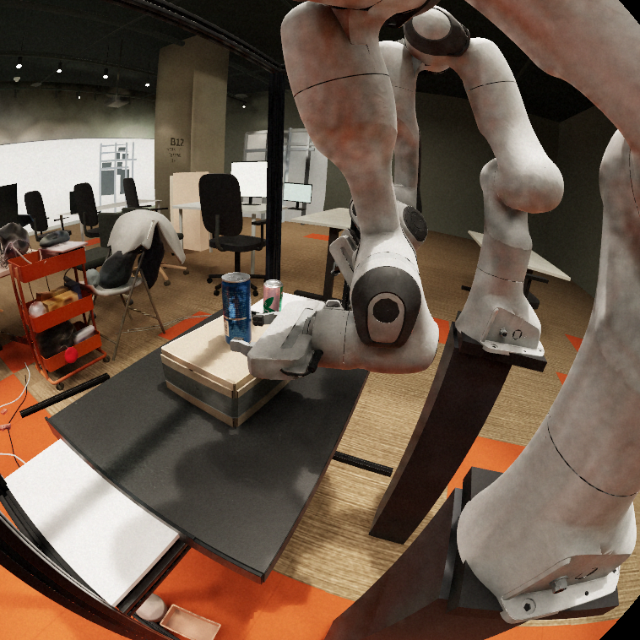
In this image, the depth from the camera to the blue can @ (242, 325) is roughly 0.56 metres.
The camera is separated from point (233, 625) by 0.61 metres.
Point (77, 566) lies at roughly 0.23 metres from the camera.
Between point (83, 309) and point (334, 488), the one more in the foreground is point (334, 488).
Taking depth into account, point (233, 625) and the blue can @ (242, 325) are 0.92 metres apart.
